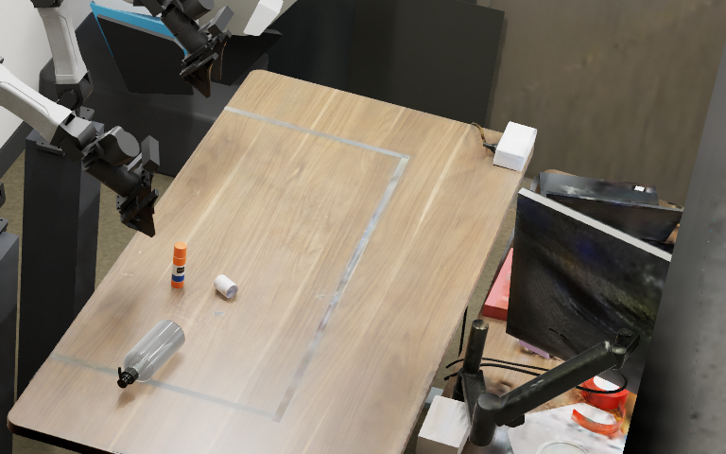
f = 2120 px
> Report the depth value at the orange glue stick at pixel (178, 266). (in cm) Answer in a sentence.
I'd estimate 447 centimetres.
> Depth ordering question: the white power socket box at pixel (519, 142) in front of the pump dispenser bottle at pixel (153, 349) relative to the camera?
no
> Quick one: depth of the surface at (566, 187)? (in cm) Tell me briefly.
Roughly 511 centimetres.
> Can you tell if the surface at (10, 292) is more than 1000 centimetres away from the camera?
no
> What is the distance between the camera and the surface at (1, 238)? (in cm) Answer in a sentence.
The camera is 458 centimetres from the surface at (1, 238).
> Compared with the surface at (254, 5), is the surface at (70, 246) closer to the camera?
yes
